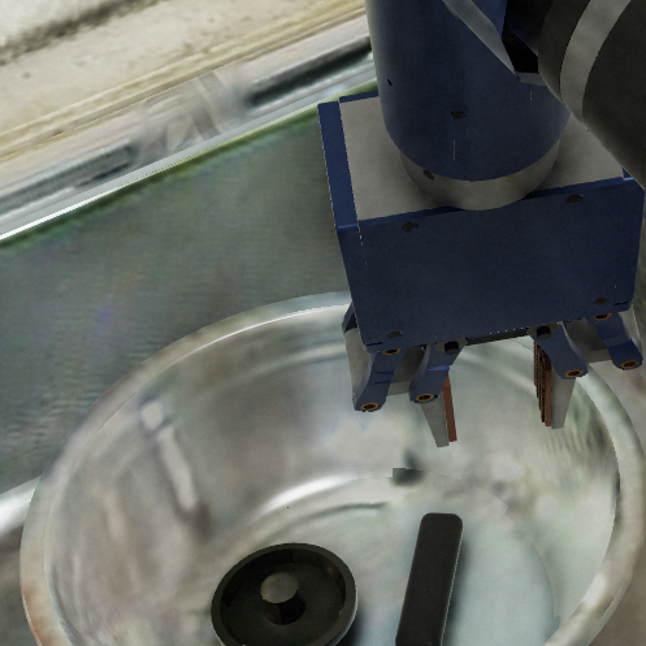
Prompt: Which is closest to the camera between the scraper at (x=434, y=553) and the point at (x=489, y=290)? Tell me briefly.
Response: Should be the point at (x=489, y=290).

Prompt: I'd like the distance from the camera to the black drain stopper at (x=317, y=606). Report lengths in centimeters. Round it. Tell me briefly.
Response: Looks like 74 centimetres.

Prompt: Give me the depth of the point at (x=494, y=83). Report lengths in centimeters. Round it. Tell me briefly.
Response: The depth is 39 centimetres.

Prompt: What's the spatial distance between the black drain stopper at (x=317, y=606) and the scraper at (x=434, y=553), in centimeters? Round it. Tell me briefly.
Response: I get 5 centimetres.

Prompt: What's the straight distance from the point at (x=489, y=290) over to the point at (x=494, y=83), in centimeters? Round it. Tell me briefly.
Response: roughly 11 centimetres

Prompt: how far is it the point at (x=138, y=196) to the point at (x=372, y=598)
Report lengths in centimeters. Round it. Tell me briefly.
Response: They're about 20 centimetres apart.

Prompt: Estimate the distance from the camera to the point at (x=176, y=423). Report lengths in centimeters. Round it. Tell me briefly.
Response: Roughly 76 centimetres from the viewpoint.

